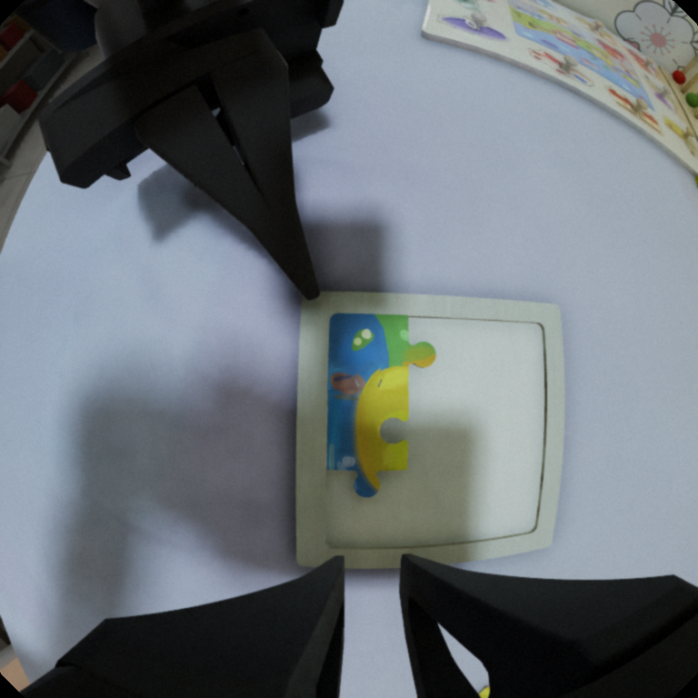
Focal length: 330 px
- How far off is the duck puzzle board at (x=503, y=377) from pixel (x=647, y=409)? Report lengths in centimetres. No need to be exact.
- Estimated: 10 centimetres.
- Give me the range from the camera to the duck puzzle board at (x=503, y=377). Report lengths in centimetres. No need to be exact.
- Approximately 12 centimetres.
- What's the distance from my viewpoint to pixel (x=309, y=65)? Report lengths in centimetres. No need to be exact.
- That's 10 centimetres.
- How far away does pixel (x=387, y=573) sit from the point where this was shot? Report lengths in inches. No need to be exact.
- 4 inches, roughly.
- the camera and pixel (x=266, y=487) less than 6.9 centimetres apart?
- No.
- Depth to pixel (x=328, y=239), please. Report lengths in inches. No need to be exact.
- 5 inches from the camera.
